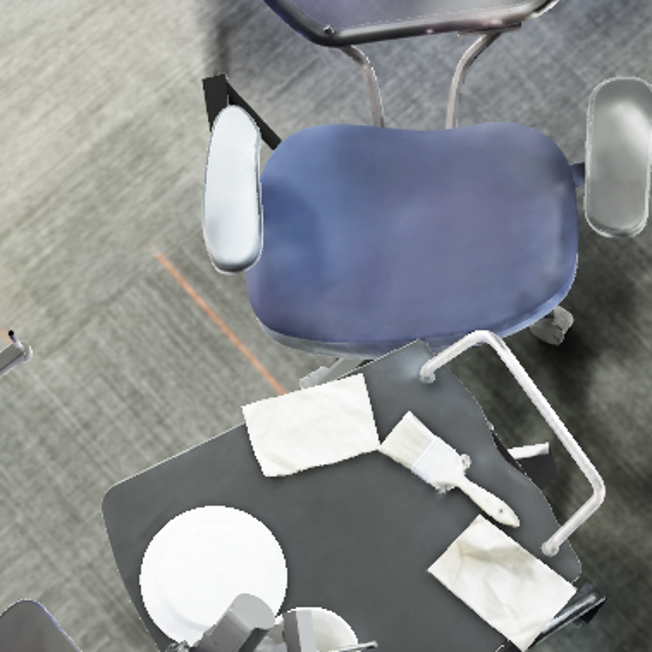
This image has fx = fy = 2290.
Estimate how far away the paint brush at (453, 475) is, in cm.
302.9
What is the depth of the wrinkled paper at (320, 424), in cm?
306.0
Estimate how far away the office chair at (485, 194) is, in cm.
319.1
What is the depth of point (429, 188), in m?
3.347
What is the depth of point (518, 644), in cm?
295.8
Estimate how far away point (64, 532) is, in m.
3.767
